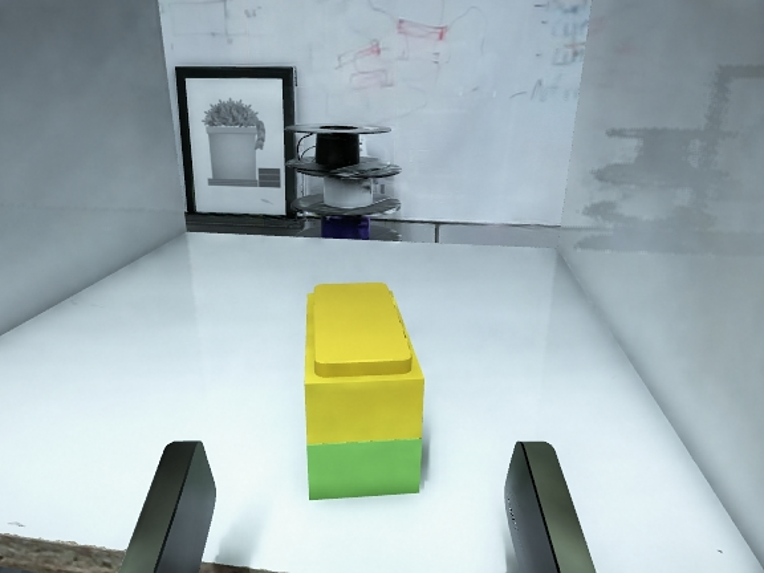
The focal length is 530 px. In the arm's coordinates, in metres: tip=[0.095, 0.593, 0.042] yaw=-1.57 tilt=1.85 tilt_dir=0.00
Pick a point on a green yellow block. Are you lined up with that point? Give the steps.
Green yellow block: at (381, 462)
Going straight down, the gripper lands at: (361, 555)
Gap right in the picture ≈ 0.005 m
Gap up in the picture ≈ 0.021 m
Picture right, in the arm's axes = (cos(yaw), sin(yaw)) = (cos(-1.57), sin(-1.57)) = (0.001, -1.000)
Picture up, in the arm's axes = (-sin(yaw), cos(yaw)) = (1.000, 0.001)
Move = gap right * picture right + gap up * picture up = 0.005 * (0.001, -1.000) + 0.021 * (1.000, 0.001) = (0.021, -0.005) m
New position = tip + move = (0.095, 0.593) + (0.021, -0.005) = (0.116, 0.588) m
Length of the move = sqrt(0.021^2 + (-0.005)^2) = 0.022 m
Lined up (within 0.02 m)? 0.022 >= 0.02, so no
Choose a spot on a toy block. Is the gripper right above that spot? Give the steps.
Toy block: at (370, 395)
Going straight down, the gripper lands at: (361, 555)
Gap right in the picture ≈ 0.002 m
Gap up in the picture ≈ 0.021 m
Picture right, in the arm's axes = (cos(yaw), sin(yaw)) = (cos(-1.57), sin(-1.57)) = (0.001, -1.000)
Picture up, in the arm's axes = (-sin(yaw), cos(yaw)) = (1.000, 0.001)
Move = gap right * picture right + gap up * picture up = 0.002 * (0.001, -1.000) + 0.021 * (1.000, 0.001) = (0.021, -0.002) m
New position = tip + move = (0.095, 0.593) + (0.021, -0.002) = (0.116, 0.591) m
Length of the move = sqrt(0.021^2 + (-0.002)^2) = 0.021 m
Lined up (within 0.02 m)? 0.021 >= 0.02, so no
